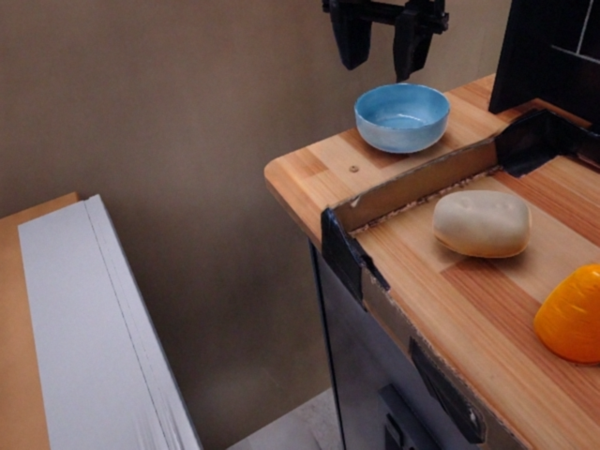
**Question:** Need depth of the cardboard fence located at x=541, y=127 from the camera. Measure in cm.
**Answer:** Approximately 36.0 cm

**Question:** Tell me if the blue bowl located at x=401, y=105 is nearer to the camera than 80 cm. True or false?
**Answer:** True

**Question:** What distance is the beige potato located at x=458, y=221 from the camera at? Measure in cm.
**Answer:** Approximately 27.1 cm

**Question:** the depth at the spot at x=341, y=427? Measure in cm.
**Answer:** Approximately 63.3 cm

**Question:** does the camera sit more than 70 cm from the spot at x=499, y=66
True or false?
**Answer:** False

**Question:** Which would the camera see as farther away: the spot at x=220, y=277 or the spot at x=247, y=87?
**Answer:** The spot at x=220, y=277

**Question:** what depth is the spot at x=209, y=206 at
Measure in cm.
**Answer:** Approximately 48.9 cm

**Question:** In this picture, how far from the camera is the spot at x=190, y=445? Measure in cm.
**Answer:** Approximately 21.3 cm

